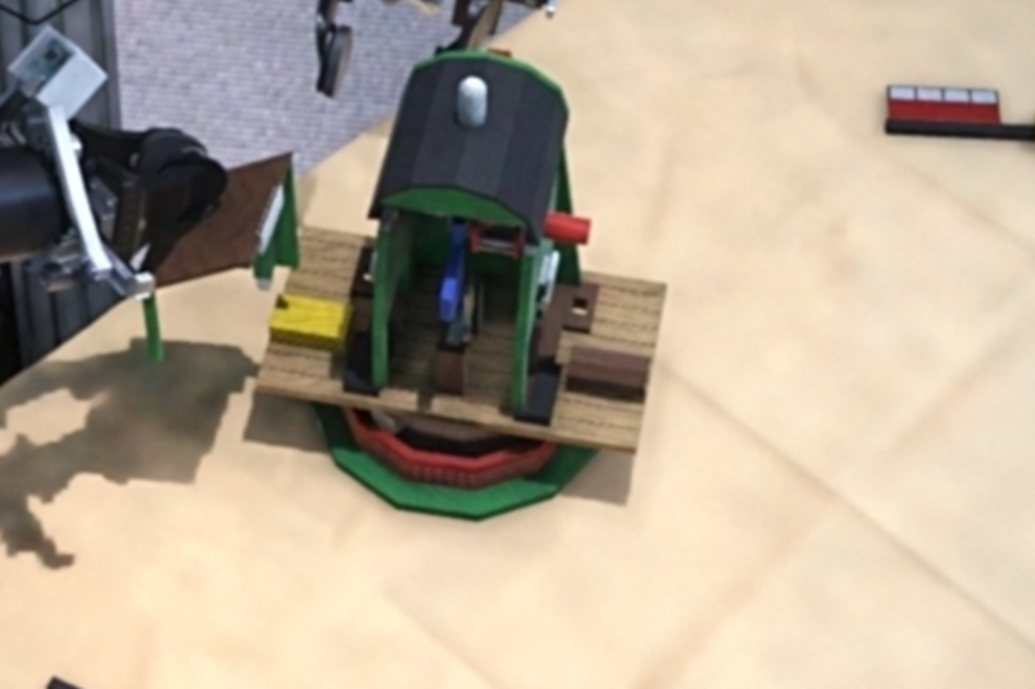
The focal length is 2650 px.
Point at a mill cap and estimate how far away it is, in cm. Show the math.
Pixel: (449, 135)
Edges: (391, 126), (557, 164)
Span in pixels = sqrt((557 - 391)^2 + (164 - 126)^2) = 170 px
True span: about 8.9 cm
Distance = focal length * true span / span in pixels = 2650 * 8.9 / 170 = 138.7 cm
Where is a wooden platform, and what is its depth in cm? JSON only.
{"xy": [311, 345], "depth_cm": 150.1}
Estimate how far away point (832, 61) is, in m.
1.715
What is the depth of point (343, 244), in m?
1.553
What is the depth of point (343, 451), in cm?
151.8
